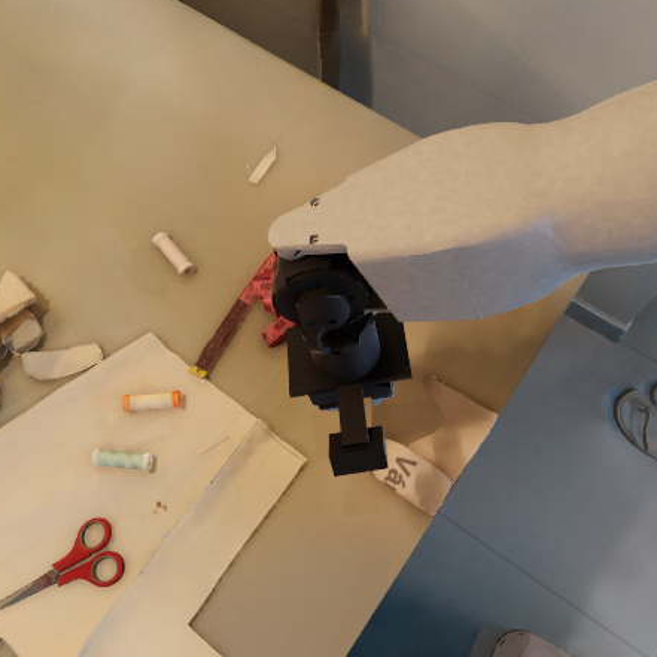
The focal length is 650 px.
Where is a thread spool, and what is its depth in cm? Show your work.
Position in the image: (161, 243)
Edge pixels: (156, 234), (190, 273)
Size in the image = sqrt((190 - 156)^2 + (273 - 234)^2) = 52 px
True size ≈ 6.1 cm
Depth = focal length * true size / size in the image = 650 * 6.1 / 52 = 76.2 cm
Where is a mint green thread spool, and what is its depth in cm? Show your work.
Position in the image: (102, 458)
Edge pixels: (92, 456), (151, 462)
Size in the image = sqrt((151 - 92)^2 + (462 - 456)^2) = 59 px
True size ≈ 5.8 cm
Depth = focal length * true size / size in the image = 650 * 5.8 / 59 = 63.9 cm
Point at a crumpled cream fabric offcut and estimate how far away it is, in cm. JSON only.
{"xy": [14, 325], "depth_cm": 71.1}
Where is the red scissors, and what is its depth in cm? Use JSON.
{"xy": [88, 568], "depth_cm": 62.0}
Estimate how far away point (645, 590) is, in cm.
135.4
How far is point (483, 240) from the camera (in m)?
0.356
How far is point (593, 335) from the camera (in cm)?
157.9
